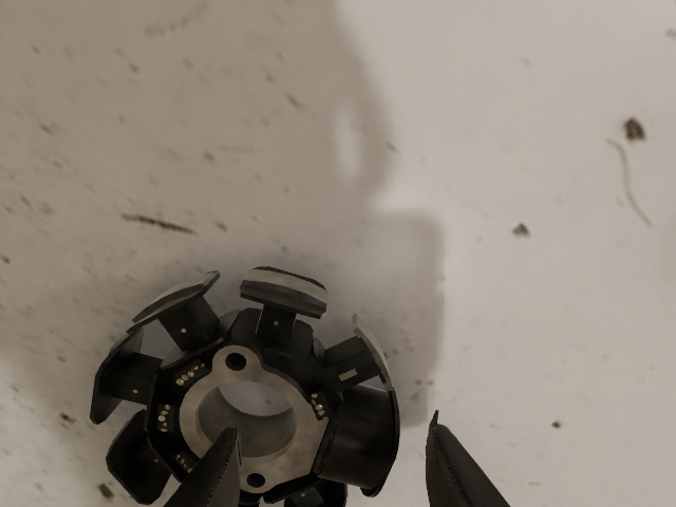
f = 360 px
up or down in the picture so the gripper points at the spot at <221, 318> up
Compute the distance between the fingertips and the black stator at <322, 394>. Measure in inches. 0.5 inches
After going 0.4 inches forward, am I still short of the spot at <221, 318>? yes
How far is it from the fingertips to the spot at <204, 401>, in inches? 1.7 inches
Please say if the spot at <221, 318> is on the left or right of the tool. left
How far should the fingers shift up or down, in the wrist frame, to be in line with the spot at <308, 459>, in inches? down by 0.6 inches
